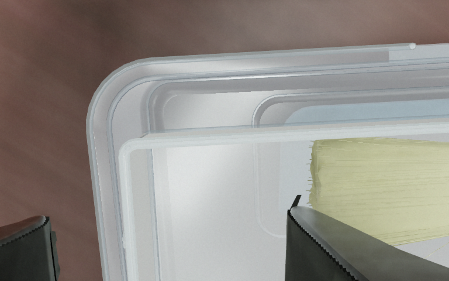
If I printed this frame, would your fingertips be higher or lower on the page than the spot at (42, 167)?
lower

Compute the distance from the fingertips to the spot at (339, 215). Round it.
about 0.04 m

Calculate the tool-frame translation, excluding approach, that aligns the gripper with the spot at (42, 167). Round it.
0.07 m to the left, 0.04 m down

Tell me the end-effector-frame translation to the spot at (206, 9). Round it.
0.00 m to the right, 0.02 m up, 0.14 m forward

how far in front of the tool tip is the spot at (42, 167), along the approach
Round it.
about 0.13 m

